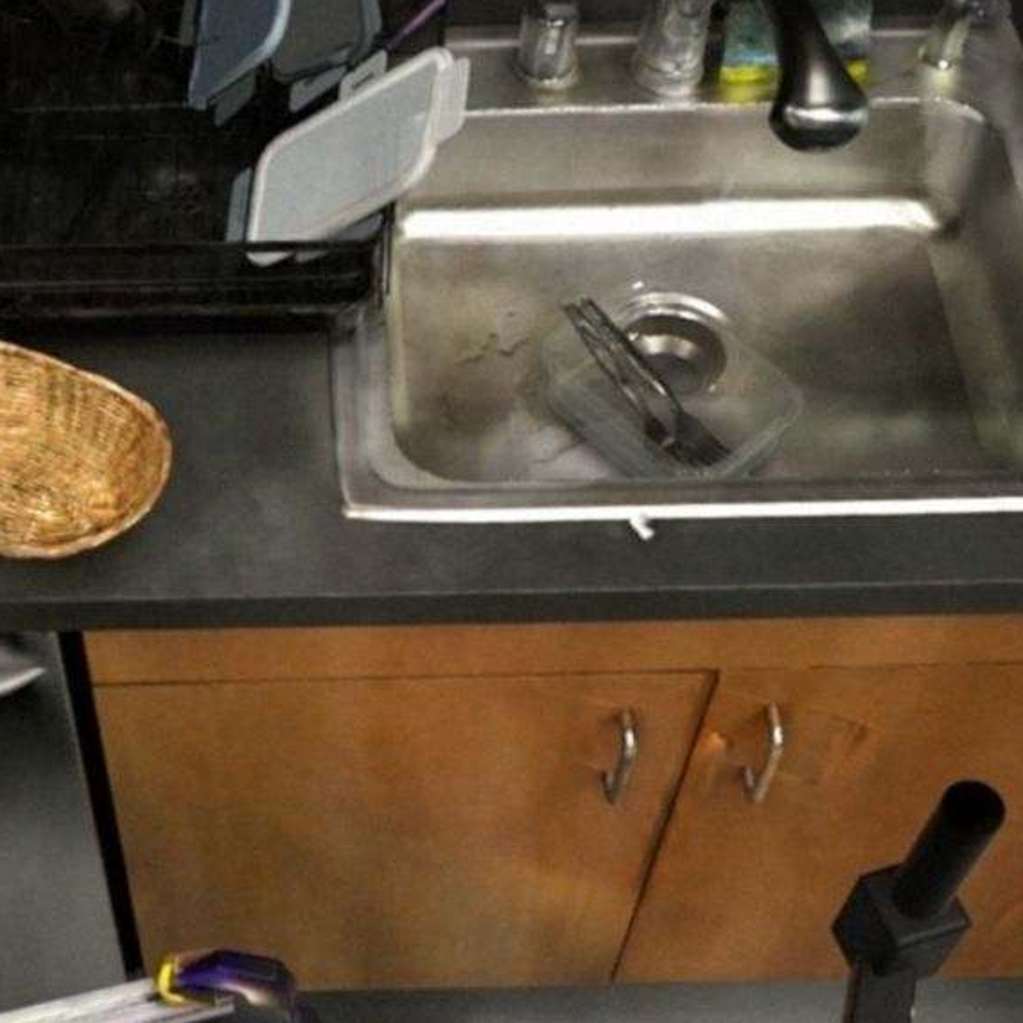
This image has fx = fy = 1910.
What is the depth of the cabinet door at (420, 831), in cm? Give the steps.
Physical span: about 45.3 cm
Opposite edges: (120, 838), (661, 826)
Apparent span = sqrt((661 - 120)^2 + (838 - 826)^2) = 541 px
Distance from the camera = focal length * physical span / apparent span = 1910 * 45.3 / 541 = 159.9 cm
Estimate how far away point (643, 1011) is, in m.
2.001
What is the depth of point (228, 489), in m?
1.303
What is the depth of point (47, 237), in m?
1.413
